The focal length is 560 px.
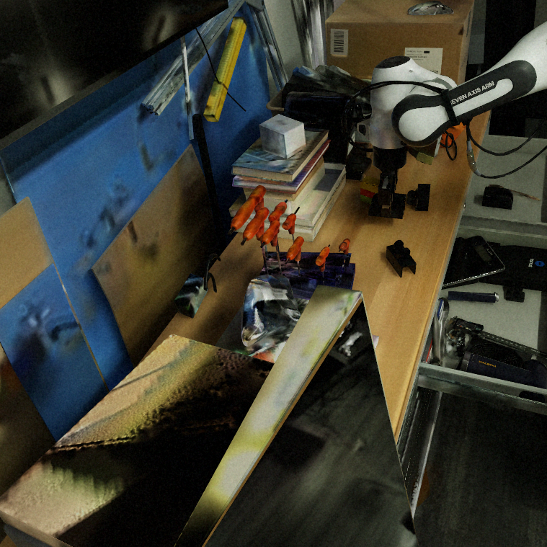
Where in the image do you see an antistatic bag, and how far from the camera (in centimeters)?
(269,308), 98.6 centimeters

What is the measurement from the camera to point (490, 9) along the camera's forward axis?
2146 mm

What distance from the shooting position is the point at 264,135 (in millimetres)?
1331

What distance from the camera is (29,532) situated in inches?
25.98

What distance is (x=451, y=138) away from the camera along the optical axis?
164.2 centimetres

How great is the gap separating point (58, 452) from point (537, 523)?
154.3 cm

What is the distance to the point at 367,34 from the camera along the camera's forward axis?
5.490ft

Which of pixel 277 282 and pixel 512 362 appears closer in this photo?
pixel 277 282

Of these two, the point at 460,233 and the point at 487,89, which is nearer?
the point at 487,89

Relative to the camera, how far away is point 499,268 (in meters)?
1.355

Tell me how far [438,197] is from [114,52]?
0.849 m

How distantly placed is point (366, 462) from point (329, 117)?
3.378ft

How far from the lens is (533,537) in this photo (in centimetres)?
166.3

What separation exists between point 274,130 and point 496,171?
871mm

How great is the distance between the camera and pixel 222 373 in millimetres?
789

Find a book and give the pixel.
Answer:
(265, 162)

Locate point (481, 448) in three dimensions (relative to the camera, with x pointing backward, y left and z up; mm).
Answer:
(-1904, -709, -595)

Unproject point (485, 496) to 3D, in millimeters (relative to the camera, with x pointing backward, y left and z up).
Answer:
(-1774, -671, -706)

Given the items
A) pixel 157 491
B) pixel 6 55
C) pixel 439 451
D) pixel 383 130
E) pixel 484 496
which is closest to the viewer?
pixel 157 491

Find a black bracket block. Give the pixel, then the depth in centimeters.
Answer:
(396, 207), 128.9 centimeters
